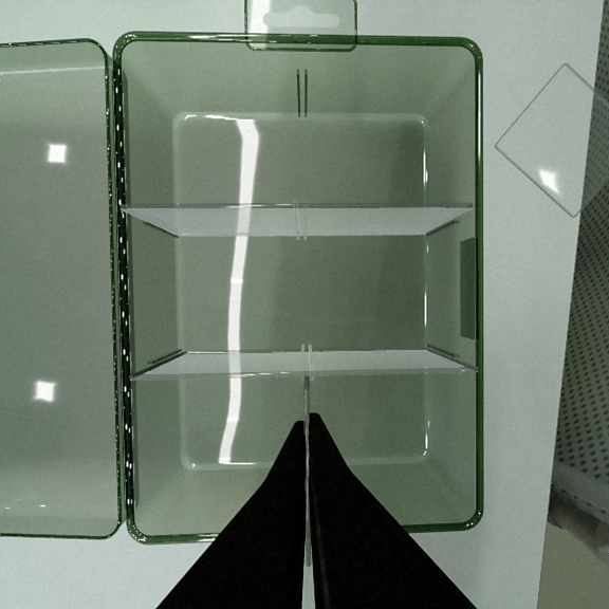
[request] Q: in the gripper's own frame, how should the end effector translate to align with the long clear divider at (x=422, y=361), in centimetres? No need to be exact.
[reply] right: 4 cm, then up: 1 cm
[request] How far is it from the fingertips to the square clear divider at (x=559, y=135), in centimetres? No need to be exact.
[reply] 17 cm
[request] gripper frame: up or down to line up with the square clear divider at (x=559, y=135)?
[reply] up
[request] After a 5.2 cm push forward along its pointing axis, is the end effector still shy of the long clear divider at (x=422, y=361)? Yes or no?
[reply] no
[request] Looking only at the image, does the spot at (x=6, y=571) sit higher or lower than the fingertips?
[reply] lower
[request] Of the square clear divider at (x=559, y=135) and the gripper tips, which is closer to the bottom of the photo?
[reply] the gripper tips
